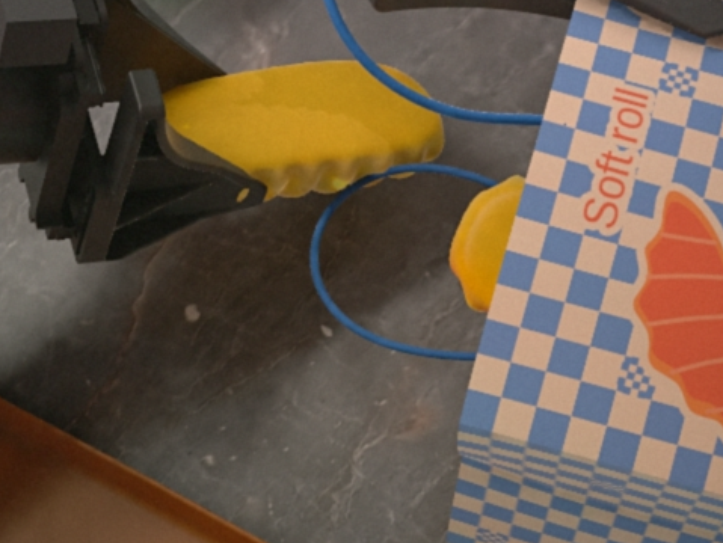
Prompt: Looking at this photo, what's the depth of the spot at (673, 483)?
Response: About 28.1 inches.

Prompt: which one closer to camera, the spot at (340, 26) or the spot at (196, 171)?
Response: The spot at (340, 26).

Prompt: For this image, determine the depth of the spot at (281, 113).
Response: About 37.6 inches.

